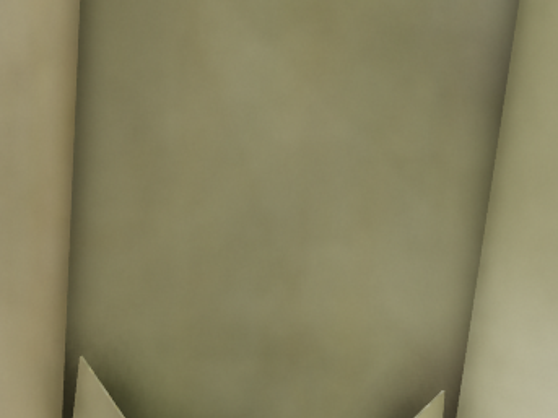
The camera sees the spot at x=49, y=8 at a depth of 18.4 centimeters.
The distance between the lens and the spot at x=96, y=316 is 20.3 centimeters.
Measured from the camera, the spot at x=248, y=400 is 20.6 centimeters away.
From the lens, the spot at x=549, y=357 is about 18.4 centimeters away.
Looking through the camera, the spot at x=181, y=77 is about 19.3 centimeters away.
